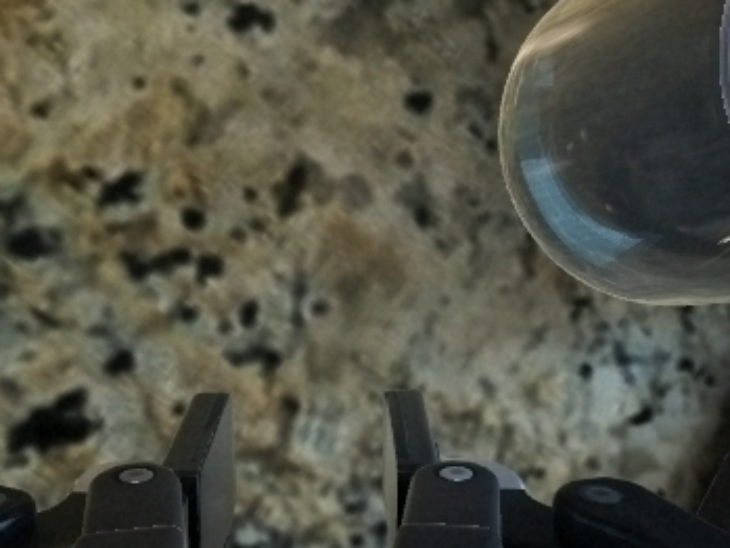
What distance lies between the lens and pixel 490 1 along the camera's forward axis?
247 mm

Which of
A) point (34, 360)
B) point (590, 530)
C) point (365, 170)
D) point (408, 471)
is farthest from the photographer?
point (365, 170)

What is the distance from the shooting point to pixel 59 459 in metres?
0.218

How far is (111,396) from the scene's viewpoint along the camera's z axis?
221mm

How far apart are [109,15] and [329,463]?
0.388ft

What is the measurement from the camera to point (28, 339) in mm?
216

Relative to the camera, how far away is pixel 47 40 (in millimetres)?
219

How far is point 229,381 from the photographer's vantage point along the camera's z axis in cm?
22.8

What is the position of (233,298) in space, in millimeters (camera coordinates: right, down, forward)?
(-31, 6, 228)

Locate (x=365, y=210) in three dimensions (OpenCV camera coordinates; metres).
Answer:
(0.000, -0.016, 0.237)

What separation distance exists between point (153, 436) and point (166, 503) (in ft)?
0.350

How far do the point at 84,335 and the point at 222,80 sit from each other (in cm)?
6.8

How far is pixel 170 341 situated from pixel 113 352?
13mm

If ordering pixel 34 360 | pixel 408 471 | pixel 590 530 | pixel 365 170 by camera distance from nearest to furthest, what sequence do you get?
1. pixel 590 530
2. pixel 408 471
3. pixel 34 360
4. pixel 365 170

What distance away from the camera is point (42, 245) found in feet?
0.714

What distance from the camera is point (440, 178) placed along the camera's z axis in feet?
0.794

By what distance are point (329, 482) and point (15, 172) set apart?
0.340ft

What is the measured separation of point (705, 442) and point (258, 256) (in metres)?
0.130

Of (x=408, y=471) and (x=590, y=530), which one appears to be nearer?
(x=590, y=530)

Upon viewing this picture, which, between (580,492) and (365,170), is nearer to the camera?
(580,492)

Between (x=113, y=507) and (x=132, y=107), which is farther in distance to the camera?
(x=132, y=107)

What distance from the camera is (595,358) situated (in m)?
0.251

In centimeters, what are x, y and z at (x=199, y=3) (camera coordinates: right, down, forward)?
(-3.9, -6.5, 22.8)
